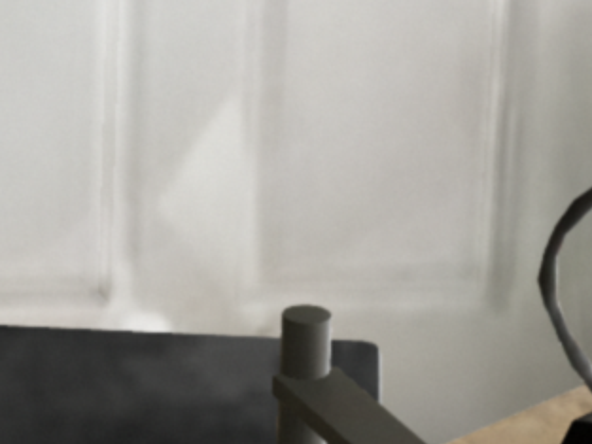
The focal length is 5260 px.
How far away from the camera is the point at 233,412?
131.91 inches

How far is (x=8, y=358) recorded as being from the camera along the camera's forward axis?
3.42 m

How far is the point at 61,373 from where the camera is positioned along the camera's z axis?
3402 millimetres

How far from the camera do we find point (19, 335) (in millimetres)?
3458

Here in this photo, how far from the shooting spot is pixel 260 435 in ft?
10.88

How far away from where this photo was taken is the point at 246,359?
135.41 inches
